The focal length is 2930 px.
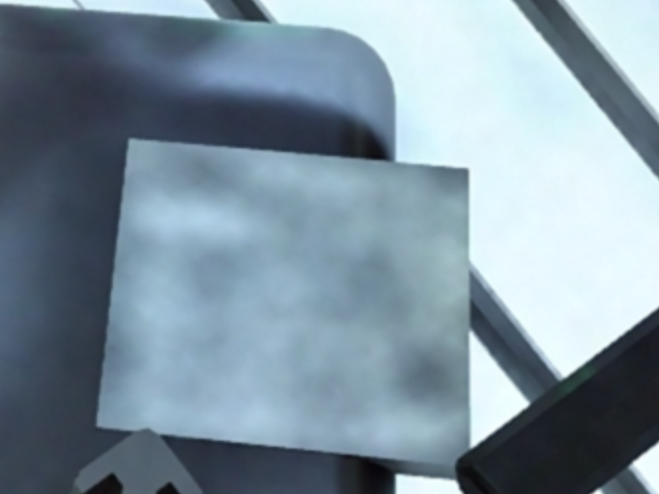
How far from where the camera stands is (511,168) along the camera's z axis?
34.2 cm

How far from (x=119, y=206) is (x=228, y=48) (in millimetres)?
21

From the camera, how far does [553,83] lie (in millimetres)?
347

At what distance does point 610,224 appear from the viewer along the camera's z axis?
34.3 cm

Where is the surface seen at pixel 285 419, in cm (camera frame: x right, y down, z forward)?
(-0.4, 1.7, 28.8)

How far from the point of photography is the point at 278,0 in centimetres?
34.3

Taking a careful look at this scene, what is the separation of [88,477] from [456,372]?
0.278 ft

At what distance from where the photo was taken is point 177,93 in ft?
0.973

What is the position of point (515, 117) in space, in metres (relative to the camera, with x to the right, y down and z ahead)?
(0.022, -0.015, 0.344)

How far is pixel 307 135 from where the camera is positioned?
0.298m

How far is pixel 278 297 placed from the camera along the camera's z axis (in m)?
0.291

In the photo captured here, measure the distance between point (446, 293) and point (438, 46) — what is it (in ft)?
0.190

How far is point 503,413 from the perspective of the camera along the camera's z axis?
0.333 m

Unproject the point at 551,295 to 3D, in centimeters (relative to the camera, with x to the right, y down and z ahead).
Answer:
(2.6, 0.6, 33.9)

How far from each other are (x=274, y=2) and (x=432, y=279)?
6.0 centimetres

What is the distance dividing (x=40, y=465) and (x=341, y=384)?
0.031 m

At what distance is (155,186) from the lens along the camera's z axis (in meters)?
0.292
